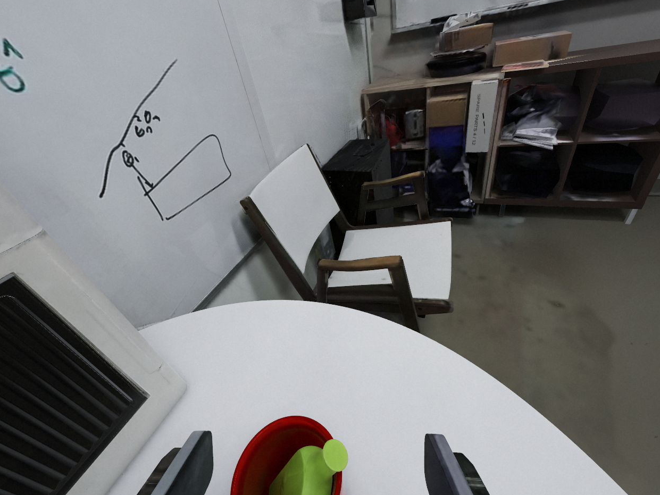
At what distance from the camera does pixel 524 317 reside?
1.236 m

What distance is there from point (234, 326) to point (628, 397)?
1.267m

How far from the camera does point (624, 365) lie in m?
1.016

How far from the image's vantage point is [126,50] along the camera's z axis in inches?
22.26

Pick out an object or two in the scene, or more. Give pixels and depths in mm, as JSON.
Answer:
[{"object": "green toy", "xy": [298, 485], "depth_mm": 235}]

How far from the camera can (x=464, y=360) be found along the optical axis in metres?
0.374

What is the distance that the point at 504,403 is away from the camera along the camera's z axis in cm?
32.6

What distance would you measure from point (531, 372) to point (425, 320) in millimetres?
417

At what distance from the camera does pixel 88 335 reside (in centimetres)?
28.9

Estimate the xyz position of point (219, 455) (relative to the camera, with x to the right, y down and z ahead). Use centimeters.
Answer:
(-12.6, 23.9, 33.3)

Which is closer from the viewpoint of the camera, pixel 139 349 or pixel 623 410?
pixel 139 349

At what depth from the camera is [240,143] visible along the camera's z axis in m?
0.868

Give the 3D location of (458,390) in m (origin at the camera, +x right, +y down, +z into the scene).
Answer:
(0.154, 0.171, 0.346)

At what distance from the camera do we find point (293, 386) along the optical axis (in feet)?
1.261

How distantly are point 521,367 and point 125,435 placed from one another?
122.2 centimetres

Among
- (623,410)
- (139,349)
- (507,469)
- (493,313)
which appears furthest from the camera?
(493,313)

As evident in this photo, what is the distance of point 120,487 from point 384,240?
40.50 inches

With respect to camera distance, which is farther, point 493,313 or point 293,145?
point 493,313
